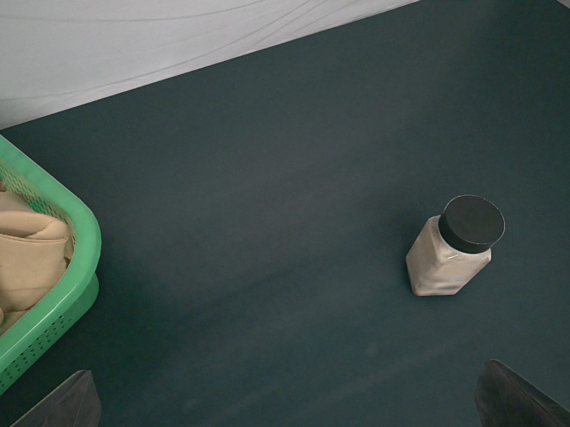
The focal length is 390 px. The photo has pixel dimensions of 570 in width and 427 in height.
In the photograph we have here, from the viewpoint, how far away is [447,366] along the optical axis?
0.333m

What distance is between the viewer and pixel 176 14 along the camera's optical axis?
0.486m

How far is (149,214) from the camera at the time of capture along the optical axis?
1.357 ft

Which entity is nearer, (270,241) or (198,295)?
(198,295)

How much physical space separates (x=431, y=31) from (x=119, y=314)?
55.2 centimetres

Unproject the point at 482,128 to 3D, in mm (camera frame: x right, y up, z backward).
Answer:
(237, 102, -471)

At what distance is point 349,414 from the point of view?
315 millimetres

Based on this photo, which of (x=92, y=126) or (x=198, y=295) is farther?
(x=92, y=126)

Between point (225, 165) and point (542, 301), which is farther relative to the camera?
point (225, 165)

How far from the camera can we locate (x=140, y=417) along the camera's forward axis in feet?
1.037

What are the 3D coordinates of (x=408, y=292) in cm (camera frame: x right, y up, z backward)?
(11.5, -7.4, -36.6)

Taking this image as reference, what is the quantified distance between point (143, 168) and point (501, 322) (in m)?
0.396

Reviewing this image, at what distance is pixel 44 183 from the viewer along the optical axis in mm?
317

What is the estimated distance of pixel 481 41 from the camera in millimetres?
555

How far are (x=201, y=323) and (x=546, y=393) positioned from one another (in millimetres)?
296

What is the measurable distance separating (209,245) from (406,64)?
36.3 cm

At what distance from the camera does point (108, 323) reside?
0.355 metres
